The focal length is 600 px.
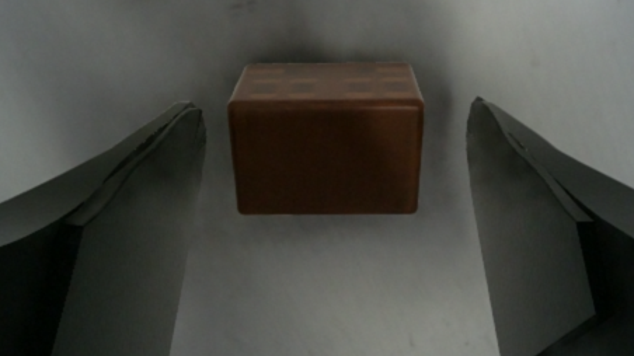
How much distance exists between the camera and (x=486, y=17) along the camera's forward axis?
0.518ft

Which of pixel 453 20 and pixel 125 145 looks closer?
pixel 125 145

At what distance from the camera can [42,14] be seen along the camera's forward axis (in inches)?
6.37

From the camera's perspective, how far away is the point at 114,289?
97 mm

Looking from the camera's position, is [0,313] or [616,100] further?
[616,100]

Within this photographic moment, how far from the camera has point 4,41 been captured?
16.5cm

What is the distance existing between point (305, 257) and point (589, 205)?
12.2 cm

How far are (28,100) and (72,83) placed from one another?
0.047 ft

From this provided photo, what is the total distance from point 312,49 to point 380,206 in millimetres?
48

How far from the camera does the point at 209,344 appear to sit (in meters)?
0.21

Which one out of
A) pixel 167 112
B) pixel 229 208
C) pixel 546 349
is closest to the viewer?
pixel 546 349

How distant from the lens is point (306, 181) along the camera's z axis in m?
0.14

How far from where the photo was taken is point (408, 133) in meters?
0.14

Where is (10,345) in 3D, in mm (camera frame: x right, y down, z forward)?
(-36, 20, 71)

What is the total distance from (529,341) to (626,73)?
95 millimetres

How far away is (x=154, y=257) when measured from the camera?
117mm

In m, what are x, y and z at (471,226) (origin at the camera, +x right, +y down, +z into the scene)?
(0.049, 0.015, 0.187)
